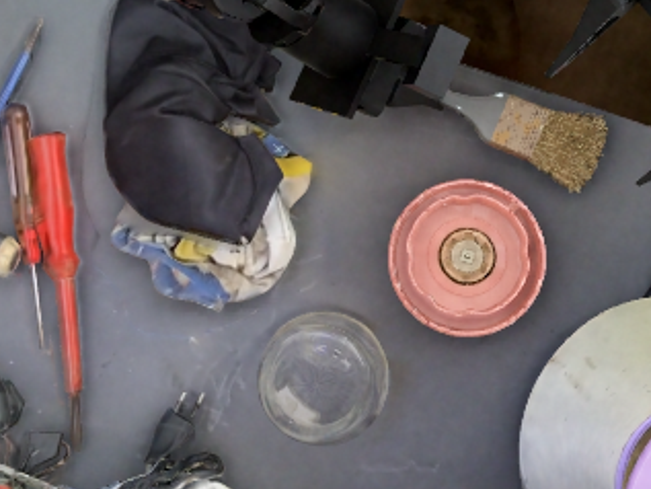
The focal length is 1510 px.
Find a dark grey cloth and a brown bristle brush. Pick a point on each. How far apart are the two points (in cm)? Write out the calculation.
Dark grey cloth: at (192, 66), depth ≈ 109.9 cm
Brown bristle brush: at (584, 138), depth ≈ 107.7 cm
Difference in the image plane ≈ 28.5 cm
Depth difference = 109.9 − 107.7 = 2.2 cm
Total distance = √(difference in the image plane² + depth difference²) = √(28.5² + 2.2²) = 28.6 cm
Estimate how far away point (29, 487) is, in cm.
111.2
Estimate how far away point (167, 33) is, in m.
1.119
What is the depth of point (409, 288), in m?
1.077
